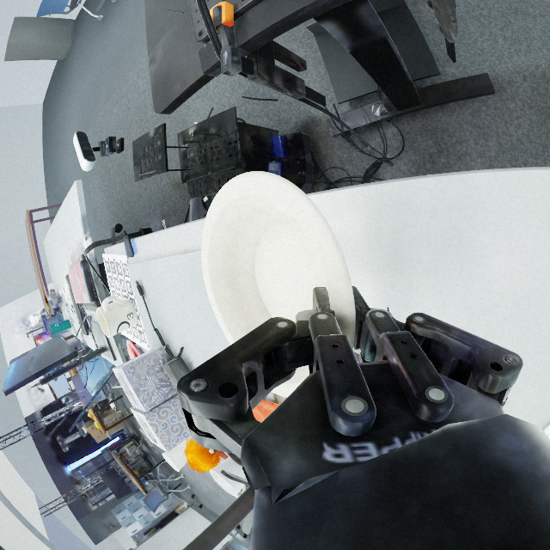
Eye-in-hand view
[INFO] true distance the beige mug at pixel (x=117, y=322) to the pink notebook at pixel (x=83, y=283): 38.0cm
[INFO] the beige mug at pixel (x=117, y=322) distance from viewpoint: 63.6cm
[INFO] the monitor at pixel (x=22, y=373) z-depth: 65.6cm
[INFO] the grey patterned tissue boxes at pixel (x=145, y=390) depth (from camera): 52.7cm
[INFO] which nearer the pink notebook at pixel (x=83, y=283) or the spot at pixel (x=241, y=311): the spot at pixel (x=241, y=311)
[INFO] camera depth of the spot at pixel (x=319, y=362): 9.0cm
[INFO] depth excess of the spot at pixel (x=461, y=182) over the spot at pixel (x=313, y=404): 13.1cm
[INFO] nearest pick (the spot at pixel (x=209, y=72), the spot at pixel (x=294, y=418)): the spot at pixel (x=294, y=418)
